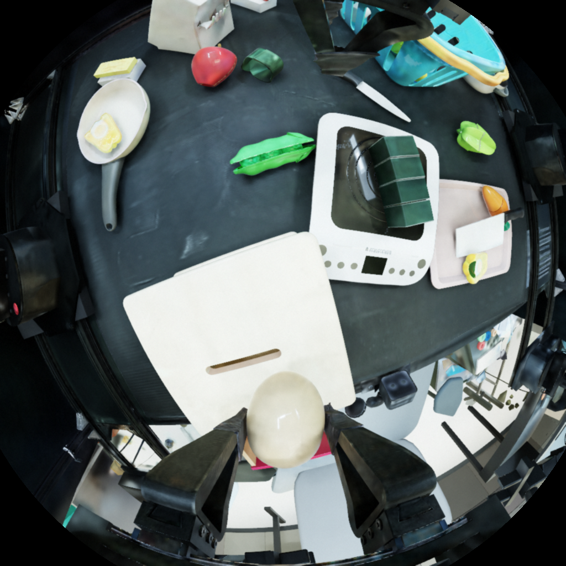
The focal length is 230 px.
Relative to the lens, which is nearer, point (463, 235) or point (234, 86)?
point (234, 86)

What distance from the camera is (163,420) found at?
0.981 ft

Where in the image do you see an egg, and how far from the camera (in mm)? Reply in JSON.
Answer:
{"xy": [282, 429], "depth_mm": 88}

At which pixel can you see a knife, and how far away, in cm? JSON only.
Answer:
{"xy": [383, 101], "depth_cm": 20.6}

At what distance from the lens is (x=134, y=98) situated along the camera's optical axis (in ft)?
0.58

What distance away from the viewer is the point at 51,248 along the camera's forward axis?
0.615 feet

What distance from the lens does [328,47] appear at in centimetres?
6.3

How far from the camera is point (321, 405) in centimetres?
10.1

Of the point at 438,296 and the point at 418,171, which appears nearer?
the point at 418,171

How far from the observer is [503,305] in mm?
292

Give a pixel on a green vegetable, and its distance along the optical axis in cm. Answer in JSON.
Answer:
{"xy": [294, 155], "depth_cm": 20.7}

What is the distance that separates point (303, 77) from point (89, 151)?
0.978 feet

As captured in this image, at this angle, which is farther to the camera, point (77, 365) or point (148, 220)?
point (77, 365)

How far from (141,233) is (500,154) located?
1.984ft

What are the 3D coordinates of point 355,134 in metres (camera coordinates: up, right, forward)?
(0.156, 0.076, 0.192)

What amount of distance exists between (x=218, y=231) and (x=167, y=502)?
24.0 centimetres

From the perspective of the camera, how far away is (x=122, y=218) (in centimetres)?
22.9

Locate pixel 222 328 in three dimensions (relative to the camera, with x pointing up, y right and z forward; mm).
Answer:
(-31, -41, 149)

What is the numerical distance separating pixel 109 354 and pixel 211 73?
40.8cm

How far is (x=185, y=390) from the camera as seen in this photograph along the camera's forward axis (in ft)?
0.52
